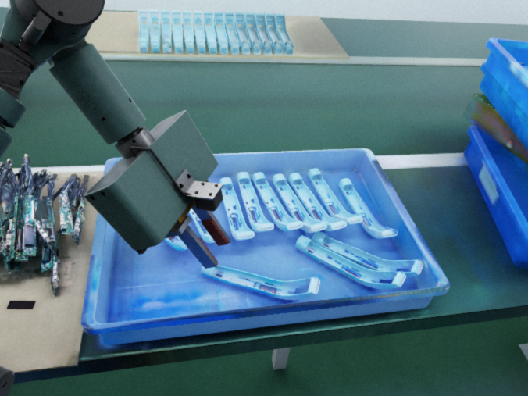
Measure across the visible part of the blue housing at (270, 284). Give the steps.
Physical size ≈ 15.6 cm
Edges: (206, 276), (318, 290)
Size in pixels = √((318 − 206)² + (290 − 276)²) = 113 px
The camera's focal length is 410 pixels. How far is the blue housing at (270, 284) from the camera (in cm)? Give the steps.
Distance from the camera = focal length × physical size / size in pixels = 410 × 15.6 / 113 = 56.6 cm
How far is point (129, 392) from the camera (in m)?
1.241
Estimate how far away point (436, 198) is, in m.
0.737
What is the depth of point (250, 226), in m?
0.645
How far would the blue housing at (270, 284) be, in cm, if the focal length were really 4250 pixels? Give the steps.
Distance from the camera = focal length × physical size / size in pixels = 4250 × 15.6 / 113 = 586.7 cm
